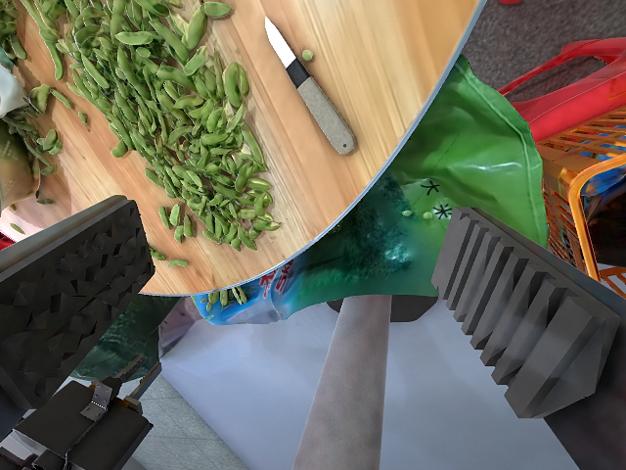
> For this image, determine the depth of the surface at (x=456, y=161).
About 0.346 m.
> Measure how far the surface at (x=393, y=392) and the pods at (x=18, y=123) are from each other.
About 1.783 m.
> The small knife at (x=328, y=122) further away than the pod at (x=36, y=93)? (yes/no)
No.
